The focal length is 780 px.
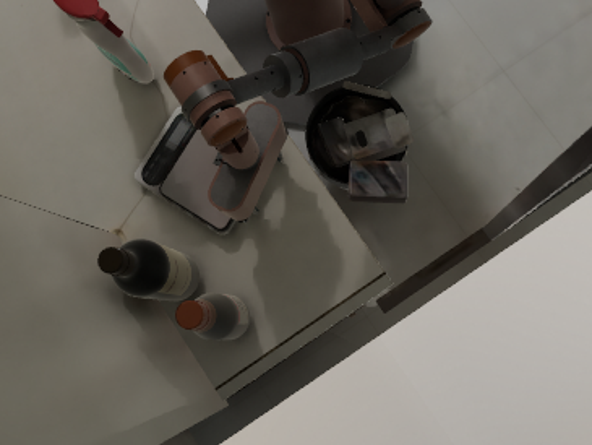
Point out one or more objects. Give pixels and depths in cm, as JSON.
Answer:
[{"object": "white spray bottle", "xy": [125, 64], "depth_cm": 109.8}, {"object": "sauce bottle", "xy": [210, 325], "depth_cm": 92.8}, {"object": "dark bottle", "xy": [153, 280], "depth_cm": 93.4}, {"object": "discarded packaging", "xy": [370, 174], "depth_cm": 162.8}]

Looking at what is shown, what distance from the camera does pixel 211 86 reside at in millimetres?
832

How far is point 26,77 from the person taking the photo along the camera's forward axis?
1213 mm

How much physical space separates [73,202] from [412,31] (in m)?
0.558

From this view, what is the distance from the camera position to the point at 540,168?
1871 millimetres

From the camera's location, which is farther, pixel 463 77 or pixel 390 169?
pixel 463 77

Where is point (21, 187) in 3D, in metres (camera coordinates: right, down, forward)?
(-0.422, -0.054, 1.190)

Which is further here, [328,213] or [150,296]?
[328,213]

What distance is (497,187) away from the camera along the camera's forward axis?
187.5cm

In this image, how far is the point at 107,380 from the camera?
746 mm

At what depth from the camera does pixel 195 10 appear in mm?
1200

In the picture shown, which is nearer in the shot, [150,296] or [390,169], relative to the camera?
[150,296]

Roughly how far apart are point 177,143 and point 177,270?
235 mm

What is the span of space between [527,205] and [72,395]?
0.951 metres

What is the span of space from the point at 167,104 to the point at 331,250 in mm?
334

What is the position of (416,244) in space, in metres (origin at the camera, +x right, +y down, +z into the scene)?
(0.285, 0.052, 1.876)

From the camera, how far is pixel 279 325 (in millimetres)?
1125

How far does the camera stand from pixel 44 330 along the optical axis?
681mm
